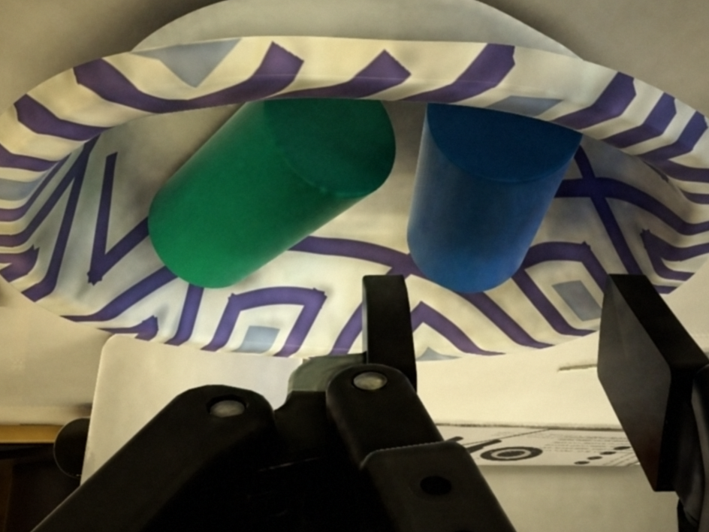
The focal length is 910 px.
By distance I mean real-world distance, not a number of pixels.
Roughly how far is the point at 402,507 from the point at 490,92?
0.062 metres

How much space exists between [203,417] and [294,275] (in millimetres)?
133

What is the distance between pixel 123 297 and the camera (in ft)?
0.715

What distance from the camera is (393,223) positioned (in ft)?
0.803

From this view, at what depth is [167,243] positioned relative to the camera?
0.205 meters

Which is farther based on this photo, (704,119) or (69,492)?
(69,492)

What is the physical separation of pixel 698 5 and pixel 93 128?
111mm

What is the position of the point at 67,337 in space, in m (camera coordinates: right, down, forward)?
(-0.112, 0.028, 0.356)

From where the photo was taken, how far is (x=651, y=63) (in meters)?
0.186

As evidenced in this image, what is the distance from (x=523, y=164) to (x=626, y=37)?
0.121 feet

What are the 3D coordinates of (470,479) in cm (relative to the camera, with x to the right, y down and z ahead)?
(1.2, 2.2, 9.5)

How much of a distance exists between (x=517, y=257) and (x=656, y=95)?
0.075 metres

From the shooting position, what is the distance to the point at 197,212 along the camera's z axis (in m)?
0.191

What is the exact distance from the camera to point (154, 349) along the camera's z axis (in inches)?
13.02

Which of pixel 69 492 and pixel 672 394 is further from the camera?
pixel 69 492

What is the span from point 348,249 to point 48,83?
0.122m

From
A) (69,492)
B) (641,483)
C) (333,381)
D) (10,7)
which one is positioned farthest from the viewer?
(641,483)

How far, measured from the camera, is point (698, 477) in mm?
126

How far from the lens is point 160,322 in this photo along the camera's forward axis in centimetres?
22.7

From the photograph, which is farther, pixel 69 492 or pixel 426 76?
pixel 69 492

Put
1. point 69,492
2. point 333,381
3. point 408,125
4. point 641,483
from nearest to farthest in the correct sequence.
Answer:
point 333,381 < point 408,125 < point 69,492 < point 641,483

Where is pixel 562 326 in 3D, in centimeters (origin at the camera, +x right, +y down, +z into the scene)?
(5.1, 1.5, 22.5)

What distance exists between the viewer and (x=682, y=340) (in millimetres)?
138
